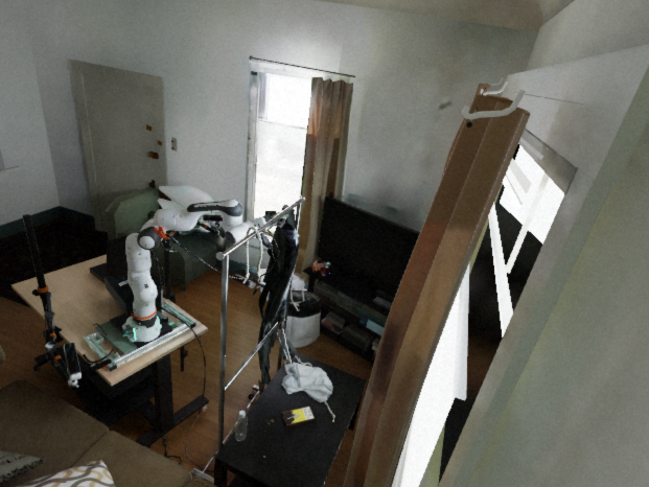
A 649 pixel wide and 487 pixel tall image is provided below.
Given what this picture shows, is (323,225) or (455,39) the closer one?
(455,39)

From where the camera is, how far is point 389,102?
313.2 centimetres

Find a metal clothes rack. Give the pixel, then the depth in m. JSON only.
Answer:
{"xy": [224, 297], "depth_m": 1.596}

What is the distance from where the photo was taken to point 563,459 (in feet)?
1.869

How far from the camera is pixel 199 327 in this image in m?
2.399

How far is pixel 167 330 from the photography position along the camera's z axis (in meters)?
2.264

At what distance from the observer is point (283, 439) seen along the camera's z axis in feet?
7.009

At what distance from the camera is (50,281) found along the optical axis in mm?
2601

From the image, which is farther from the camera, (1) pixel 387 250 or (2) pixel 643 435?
(1) pixel 387 250

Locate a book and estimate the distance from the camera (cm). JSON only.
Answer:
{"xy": [291, 418], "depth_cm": 223.8}

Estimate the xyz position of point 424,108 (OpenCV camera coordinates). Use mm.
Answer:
(795, -1070, 3060)

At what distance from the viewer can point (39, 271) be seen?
2.009 m

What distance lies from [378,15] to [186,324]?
2.596 metres

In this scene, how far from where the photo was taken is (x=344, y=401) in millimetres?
2420

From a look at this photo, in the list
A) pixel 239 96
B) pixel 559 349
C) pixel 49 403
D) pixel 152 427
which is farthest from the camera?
pixel 239 96

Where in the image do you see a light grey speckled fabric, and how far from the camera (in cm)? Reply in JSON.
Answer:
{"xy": [5, 470], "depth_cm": 166.7}

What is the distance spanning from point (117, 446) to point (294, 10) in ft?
10.550

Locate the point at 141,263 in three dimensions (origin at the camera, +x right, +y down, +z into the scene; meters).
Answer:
(-0.920, 0.103, 1.950)

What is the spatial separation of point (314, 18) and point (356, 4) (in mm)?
357

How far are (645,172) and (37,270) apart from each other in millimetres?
2438
